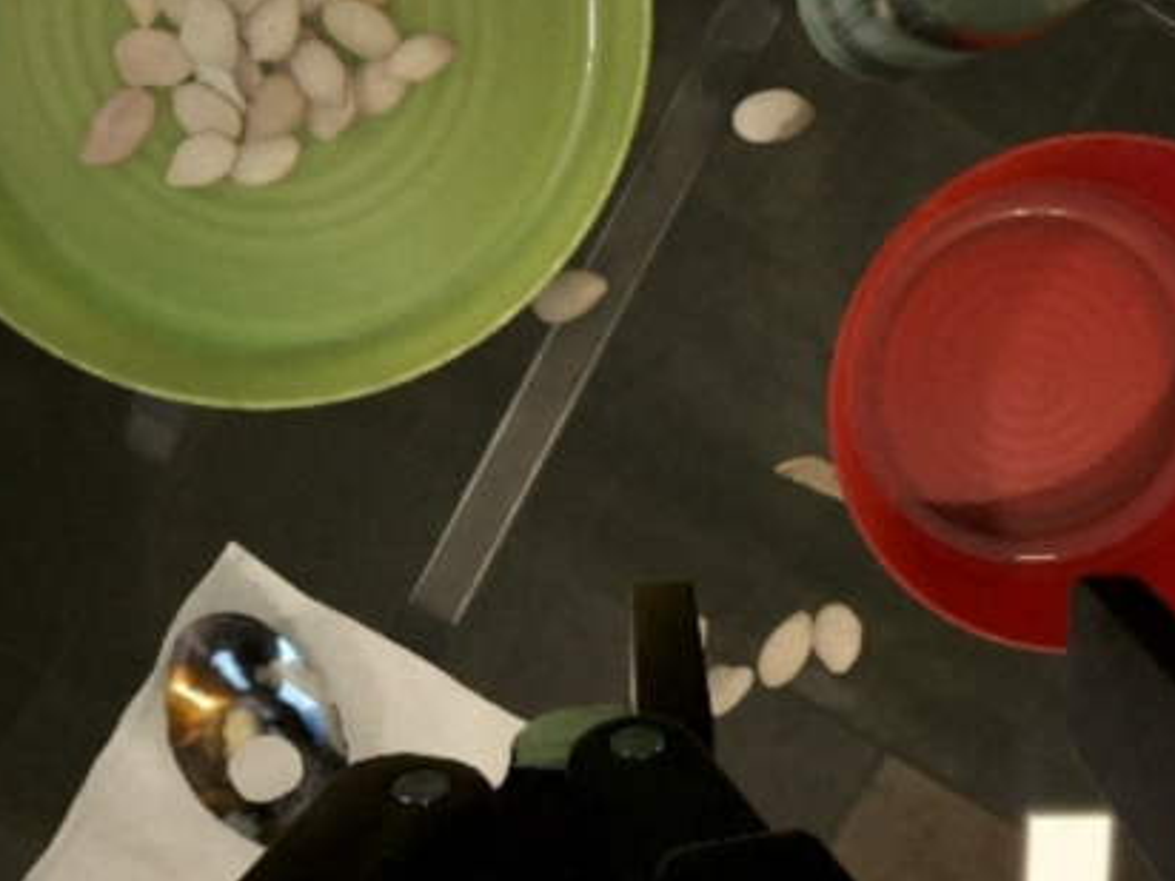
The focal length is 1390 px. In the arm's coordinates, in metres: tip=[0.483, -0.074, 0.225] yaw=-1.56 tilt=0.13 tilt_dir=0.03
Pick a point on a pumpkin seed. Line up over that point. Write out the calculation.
Pumpkin seed: pixel (283, 7)
Spot straight below the gripper: (733, 409)
Error right in the image: about -0.108 m
Error up in the image: about 0.099 m
Image right, in the arm's axes = (cos(yaw), sin(yaw)) = (cos(-1.56), sin(-1.56)) = (0.011, -1.000)
Image up, in the arm's axes = (-sin(yaw), cos(yaw)) = (1.000, 0.011)
Move = error right * image right + error up * image up = -0.108 * (0.011, -1.000) + 0.099 * (1.000, 0.011) = (0.098, 0.109) m
Target = tip + move = (0.483, -0.074) + (0.098, 0.109) = (0.581, 0.035) m
Length of the move = sqrt(0.098^2 + 0.109^2) = 0.147 m
Lined up already (within 0.02 m)? 0.147 >= 0.02, so no
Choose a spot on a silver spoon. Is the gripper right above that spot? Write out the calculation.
Silver spoon: pixel (235, 657)
Spot straight below the gripper: (733, 409)
Error right in the image: about -0.127 m
Error up in the image: about -0.059 m
Image right, in the arm's axes = (cos(yaw), sin(yaw)) = (cos(-1.56), sin(-1.56)) = (0.011, -1.000)
Image up, in the arm's axes = (-sin(yaw), cos(yaw)) = (1.000, 0.011)
Move = error right * image right + error up * image up = -0.127 * (0.011, -1.000) + (-0.059) * (1.000, 0.011) = (-0.060, 0.126) m
Target = tip + move = (0.483, -0.074) + (-0.060, 0.126) = (0.423, 0.052) m
Length of the move = sqrt((-0.060)^2 + 0.126^2) = 0.140 m
Lined up (within 0.02 m)? 0.140 >= 0.02, so no
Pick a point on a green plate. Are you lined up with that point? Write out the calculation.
Green plate: pixel (526, 112)
Spot straight below the gripper: (733, 409)
Error right in the image: about -0.052 m
Error up in the image: about 0.076 m
Image right, in the arm's axes = (cos(yaw), sin(yaw)) = (cos(-1.56), sin(-1.56)) = (0.011, -1.000)
Image up, in the arm's axes = (-sin(yaw), cos(yaw)) = (1.000, 0.011)
Move = error right * image right + error up * image up = -0.052 * (0.011, -1.000) + 0.076 * (1.000, 0.011) = (0.075, 0.053) m
Target = tip + move = (0.483, -0.074) + (0.075, 0.053) = (0.558, -0.021) m
Length of the move = sqrt(0.075^2 + 0.053^2) = 0.092 m
Lined up (within 0.02 m)? 0.092 >= 0.02, so no
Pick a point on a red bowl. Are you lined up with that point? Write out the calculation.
Red bowl: pixel (962, 397)
Spot straight below the gripper: (733, 409)
Error right in the image: about 0.059 m
Error up in the image: about 0.003 m
Image right, in the arm's axes = (cos(yaw), sin(yaw)) = (cos(-1.56), sin(-1.56)) = (0.011, -1.000)
Image up, in the arm's axes = (-sin(yaw), cos(yaw)) = (1.000, 0.011)
Move = error right * image right + error up * image up = 0.059 * (0.011, -1.000) + 0.003 * (1.000, 0.011) = (0.004, -0.059) m
Target = tip + move = (0.483, -0.074) + (0.004, -0.059) = (0.487, -0.133) m
Length of the move = sqrt(0.004^2 + (-0.059)^2) = 0.059 m
Lined up (within 0.02 m)? 0.059 >= 0.02, so no
